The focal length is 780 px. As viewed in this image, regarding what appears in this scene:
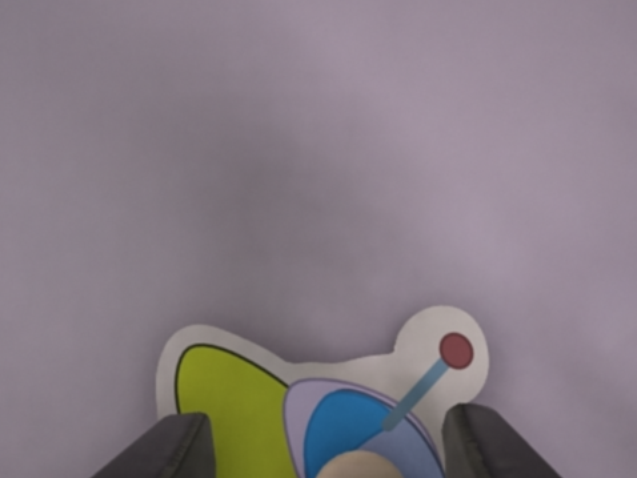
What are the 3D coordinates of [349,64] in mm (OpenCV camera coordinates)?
(5, -28, 128)

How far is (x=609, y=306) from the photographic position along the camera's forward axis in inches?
4.60

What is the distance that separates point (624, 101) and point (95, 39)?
0.284 ft

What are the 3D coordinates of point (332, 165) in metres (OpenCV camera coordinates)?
(0.002, -0.012, 0.123)

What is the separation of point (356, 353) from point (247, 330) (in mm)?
17

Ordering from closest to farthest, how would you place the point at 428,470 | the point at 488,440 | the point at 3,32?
the point at 488,440, the point at 428,470, the point at 3,32

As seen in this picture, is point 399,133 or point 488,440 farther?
point 399,133

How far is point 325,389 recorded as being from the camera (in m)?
0.111

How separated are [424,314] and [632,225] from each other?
0.119ft

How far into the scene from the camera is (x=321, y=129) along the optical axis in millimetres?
125

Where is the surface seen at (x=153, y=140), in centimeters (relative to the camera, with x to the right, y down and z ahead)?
(-2.6, -1.6, 12.5)

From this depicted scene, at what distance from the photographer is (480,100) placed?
0.412 ft

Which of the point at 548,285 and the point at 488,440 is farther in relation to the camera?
the point at 548,285

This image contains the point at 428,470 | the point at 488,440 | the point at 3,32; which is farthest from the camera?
the point at 3,32

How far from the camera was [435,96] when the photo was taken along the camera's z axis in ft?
0.414

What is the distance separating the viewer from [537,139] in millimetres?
124

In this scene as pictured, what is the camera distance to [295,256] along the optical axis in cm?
12.0

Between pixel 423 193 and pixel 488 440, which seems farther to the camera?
pixel 423 193

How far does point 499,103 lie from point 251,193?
0.139ft

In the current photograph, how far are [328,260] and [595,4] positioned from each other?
2.44 inches

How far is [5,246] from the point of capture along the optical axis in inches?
4.78

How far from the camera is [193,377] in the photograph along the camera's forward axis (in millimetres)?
112

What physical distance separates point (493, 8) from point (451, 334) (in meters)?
0.056
